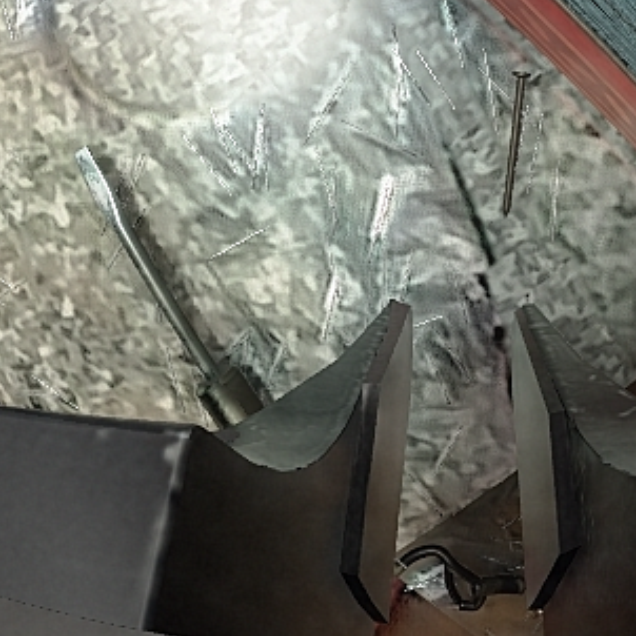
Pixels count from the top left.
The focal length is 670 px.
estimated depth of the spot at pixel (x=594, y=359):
20.1 centimeters
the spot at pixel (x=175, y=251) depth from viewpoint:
20.1 centimeters
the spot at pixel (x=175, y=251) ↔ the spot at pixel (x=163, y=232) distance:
0.7 centimeters
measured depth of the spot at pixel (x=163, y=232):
19.9 centimeters
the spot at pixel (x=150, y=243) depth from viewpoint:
20.1 centimeters
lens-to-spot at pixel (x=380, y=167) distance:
18.7 centimeters
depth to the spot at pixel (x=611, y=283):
19.2 centimeters
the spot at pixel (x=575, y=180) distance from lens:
18.2 centimeters
